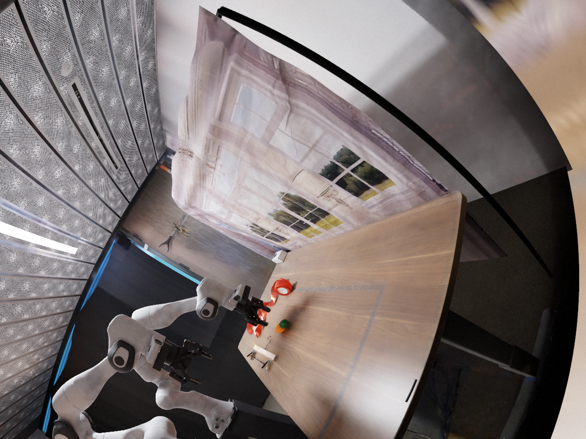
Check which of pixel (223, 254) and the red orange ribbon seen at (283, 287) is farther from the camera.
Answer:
pixel (223, 254)
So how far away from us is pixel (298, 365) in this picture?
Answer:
0.870 metres
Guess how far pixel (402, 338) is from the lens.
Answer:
0.534 metres
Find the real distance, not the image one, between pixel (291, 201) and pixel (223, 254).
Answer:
2.041 metres
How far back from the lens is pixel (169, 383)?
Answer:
1.053 metres
